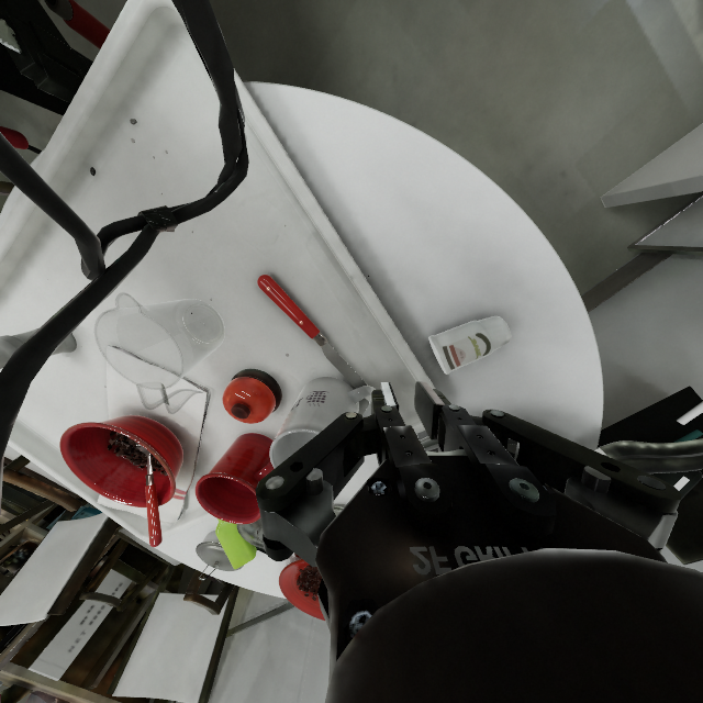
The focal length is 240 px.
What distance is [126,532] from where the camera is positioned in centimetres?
111.2

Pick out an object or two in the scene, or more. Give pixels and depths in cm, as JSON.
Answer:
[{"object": "small container", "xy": [461, 345], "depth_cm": 23.3}, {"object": "orange kitchen timer", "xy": [247, 399], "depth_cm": 28.5}, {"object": "guest chair", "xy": [191, 655], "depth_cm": 105.3}, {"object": "clear pitcher", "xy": [178, 342], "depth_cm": 21.0}, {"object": "red handled knife", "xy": [289, 308], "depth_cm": 26.2}, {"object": "red plate", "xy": [310, 605], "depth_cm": 53.8}]

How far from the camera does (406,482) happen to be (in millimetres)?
67

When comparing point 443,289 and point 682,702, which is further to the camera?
point 443,289

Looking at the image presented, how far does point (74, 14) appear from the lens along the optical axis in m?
0.229

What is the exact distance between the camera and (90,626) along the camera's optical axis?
3.463 ft

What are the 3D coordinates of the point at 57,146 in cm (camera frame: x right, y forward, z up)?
(-26.2, 21.3, 18.3)

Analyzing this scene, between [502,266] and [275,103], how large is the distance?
0.831 ft

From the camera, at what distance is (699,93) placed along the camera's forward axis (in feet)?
2.153

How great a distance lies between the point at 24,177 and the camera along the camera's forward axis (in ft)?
0.165

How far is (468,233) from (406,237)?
5.8 centimetres

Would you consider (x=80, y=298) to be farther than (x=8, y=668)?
No

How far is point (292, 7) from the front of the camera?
0.678 m

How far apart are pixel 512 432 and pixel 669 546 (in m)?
0.594

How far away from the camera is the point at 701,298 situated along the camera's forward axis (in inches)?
23.28

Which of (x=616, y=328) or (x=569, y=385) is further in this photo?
(x=616, y=328)

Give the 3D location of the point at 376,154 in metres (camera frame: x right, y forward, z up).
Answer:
(0.022, 0.212, 0.175)

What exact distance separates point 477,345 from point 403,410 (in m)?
0.127
